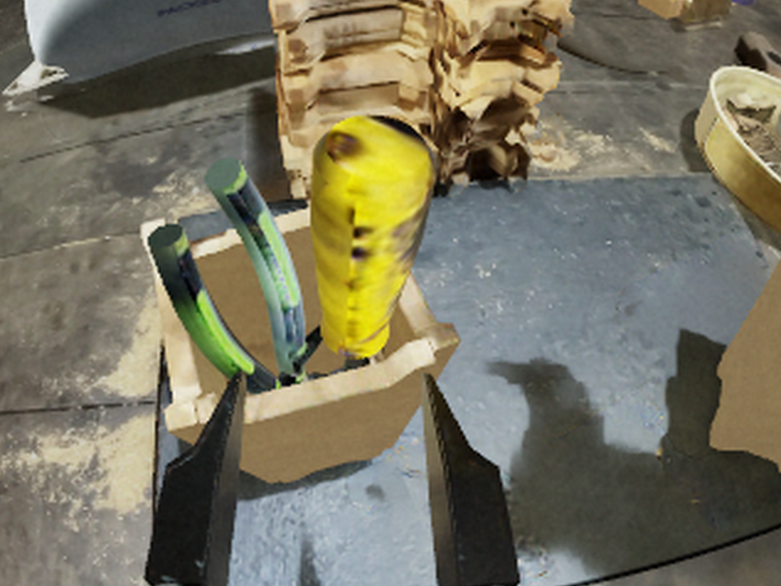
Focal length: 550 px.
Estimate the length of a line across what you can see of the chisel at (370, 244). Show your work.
Real size ≈ 3.4 cm
Edges: (312, 244), (420, 244)
Size in pixels = 420 - 312 = 108 px
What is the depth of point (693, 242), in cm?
41.9
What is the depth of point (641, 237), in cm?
42.6
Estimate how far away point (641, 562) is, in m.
0.294
